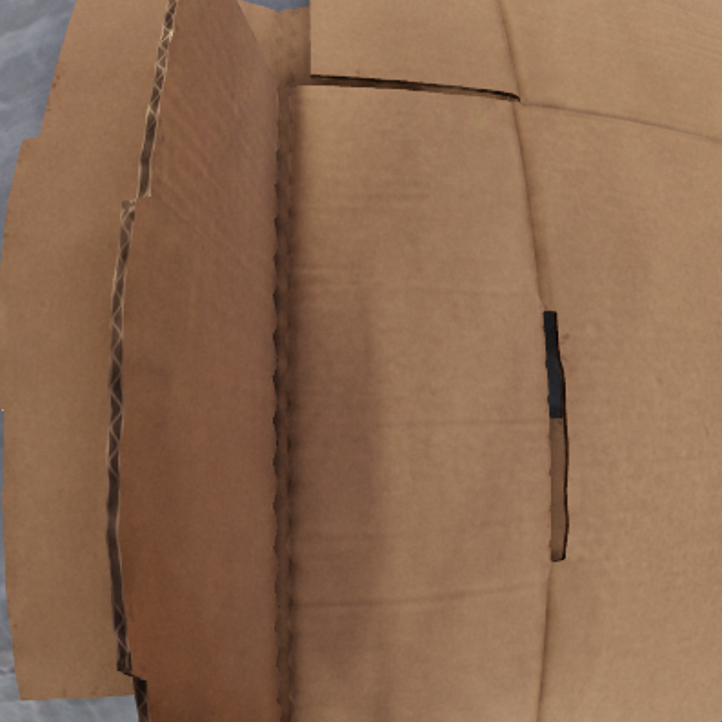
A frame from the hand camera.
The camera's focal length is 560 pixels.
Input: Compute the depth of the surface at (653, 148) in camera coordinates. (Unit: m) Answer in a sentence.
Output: It's 0.141 meters away.
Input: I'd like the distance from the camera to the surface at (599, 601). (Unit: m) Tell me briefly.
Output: Somewhere near 0.120 meters.
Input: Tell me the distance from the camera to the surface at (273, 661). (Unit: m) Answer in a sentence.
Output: It's roughly 0.105 meters from the lens.
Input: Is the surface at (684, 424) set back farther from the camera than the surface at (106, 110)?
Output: Yes
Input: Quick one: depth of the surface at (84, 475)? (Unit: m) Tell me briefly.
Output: Roughly 0.096 meters.
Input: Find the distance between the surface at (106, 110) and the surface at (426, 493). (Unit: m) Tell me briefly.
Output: approx 0.112 meters
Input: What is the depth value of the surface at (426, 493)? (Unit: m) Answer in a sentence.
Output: It's about 0.119 meters away.
